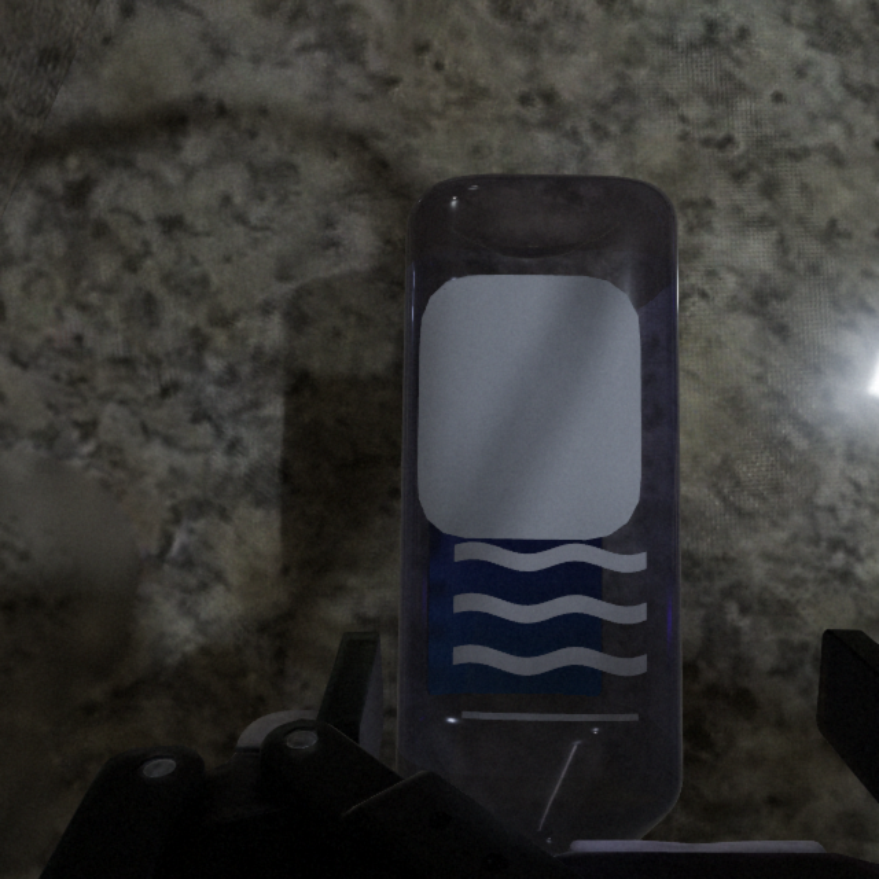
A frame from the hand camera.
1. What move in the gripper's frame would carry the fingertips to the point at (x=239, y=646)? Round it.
In gripper coordinates, the offset from the fingertips to the point at (x=239, y=646) is 9 centimeters left, 2 centimeters down and 4 centimeters forward.
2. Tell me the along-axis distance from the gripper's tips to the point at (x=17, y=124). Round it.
It's 7 centimeters.
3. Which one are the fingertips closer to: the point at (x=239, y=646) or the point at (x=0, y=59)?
It would be the point at (x=239, y=646).
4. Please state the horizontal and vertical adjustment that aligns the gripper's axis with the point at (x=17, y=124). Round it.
Needs 15 centimeters left and 12 centimeters up to point at the point at (x=17, y=124).
